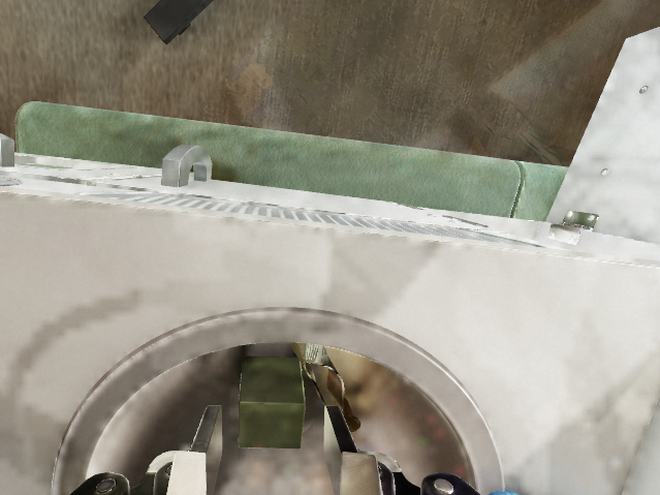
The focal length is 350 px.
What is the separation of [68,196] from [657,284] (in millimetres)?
189

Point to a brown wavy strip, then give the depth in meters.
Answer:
[314, 350], 0.161 meters

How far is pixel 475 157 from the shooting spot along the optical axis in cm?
56.8

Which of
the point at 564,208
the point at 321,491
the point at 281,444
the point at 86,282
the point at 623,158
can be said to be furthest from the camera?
the point at 564,208

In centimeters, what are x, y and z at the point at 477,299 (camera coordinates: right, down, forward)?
(4.5, 1.6, 12.2)

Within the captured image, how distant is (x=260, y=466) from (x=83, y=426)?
0.113 metres

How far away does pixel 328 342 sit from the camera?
0.114 m

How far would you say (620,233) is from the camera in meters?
0.458

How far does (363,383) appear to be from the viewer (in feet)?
0.586

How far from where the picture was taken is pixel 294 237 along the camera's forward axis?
107 mm

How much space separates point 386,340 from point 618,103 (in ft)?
1.816

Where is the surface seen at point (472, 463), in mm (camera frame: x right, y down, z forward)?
(47, 76, 135)

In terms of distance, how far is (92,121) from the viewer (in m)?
0.441

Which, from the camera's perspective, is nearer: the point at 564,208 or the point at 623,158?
the point at 623,158

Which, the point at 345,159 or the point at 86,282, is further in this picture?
the point at 345,159

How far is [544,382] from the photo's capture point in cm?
13.4

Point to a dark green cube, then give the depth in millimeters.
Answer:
(263, 412), 150 millimeters

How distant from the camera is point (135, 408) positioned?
13.6 cm

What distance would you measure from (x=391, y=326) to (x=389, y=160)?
44.1 cm
